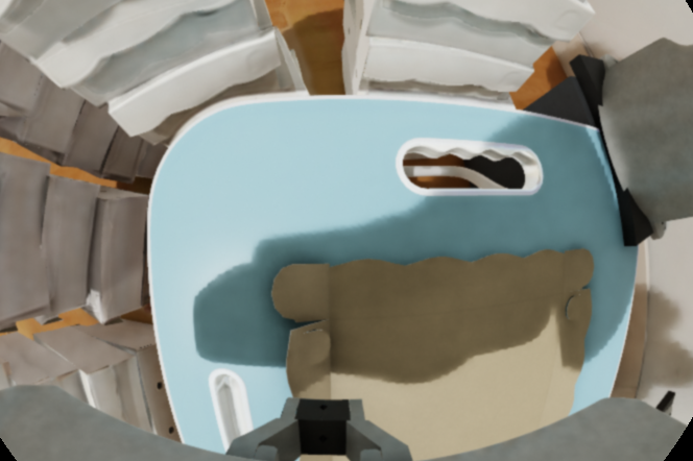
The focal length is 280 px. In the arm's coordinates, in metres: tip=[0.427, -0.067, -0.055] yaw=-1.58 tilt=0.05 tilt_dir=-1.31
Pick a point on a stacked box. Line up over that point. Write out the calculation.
Stacked box: pixel (65, 249)
Spot straight below the gripper: (325, 373)
Offset right in the picture ≈ -0.250 m
Offset up in the picture ≈ 0.053 m
Picture right, in the arm's axes = (cos(yaw), sin(yaw)) = (cos(-1.58), sin(-1.58)) = (-0.009, -1.000)
Picture up, in the arm's axes = (-sin(yaw), cos(yaw)) = (1.000, -0.009)
Move = offset right × picture right + offset up × picture up = -0.250 × (-0.009, -1.000) + 0.053 × (1.000, -0.009) = (0.055, 0.250) m
New position = tip + move = (0.427, -0.067) + (0.055, 0.250) = (0.482, 0.183) m
Distance to move = √(0.055² + 0.250²) = 0.256 m
Lined up to begin with (within 0.02 m)? 0.256 ≥ 0.02, so no
